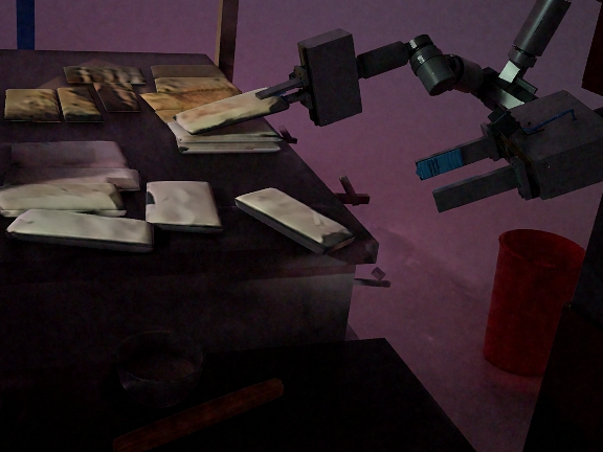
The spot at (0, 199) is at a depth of 105.7 centimeters.
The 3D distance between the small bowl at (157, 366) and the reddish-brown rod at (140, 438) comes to 13.6 centimeters.
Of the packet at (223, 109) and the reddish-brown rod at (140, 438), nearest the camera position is the reddish-brown rod.
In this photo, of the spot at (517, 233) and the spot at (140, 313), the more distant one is the spot at (517, 233).
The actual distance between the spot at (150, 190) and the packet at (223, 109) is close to 28.1 centimeters.
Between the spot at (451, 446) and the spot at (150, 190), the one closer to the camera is the spot at (451, 446).
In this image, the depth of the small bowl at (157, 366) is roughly 101.0 centimeters.
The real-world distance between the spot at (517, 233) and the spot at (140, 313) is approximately 199.6 centimeters.
